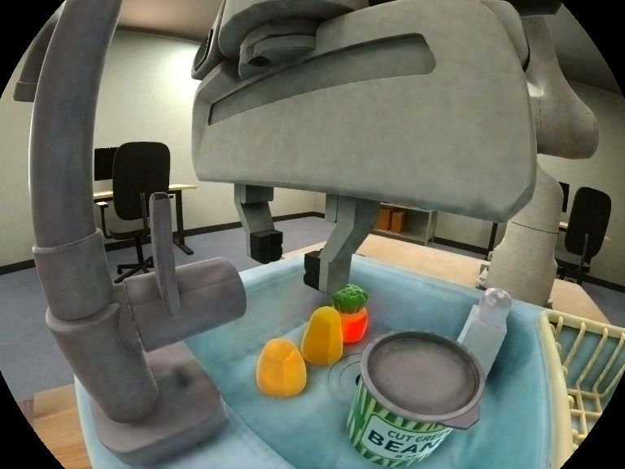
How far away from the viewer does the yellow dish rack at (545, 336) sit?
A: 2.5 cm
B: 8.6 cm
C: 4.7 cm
B
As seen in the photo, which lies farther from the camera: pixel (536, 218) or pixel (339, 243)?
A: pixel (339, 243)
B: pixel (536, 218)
B
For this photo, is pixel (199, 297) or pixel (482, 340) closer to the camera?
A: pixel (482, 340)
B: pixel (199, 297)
B
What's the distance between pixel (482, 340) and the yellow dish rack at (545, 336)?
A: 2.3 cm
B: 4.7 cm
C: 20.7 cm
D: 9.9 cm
B
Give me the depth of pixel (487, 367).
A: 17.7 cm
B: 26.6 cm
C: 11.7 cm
C
